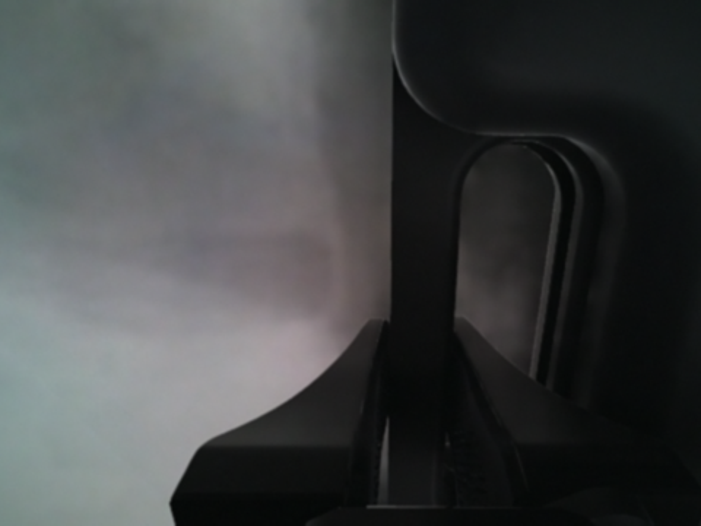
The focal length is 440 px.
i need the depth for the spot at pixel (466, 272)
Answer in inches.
~4.9 inches
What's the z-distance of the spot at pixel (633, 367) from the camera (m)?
~0.070 meters
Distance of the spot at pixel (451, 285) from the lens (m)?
~0.088 meters
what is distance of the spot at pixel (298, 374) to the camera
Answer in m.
~0.146 meters
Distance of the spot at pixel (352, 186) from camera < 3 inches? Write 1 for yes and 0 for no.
0
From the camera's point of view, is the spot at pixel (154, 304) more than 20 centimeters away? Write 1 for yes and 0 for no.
0
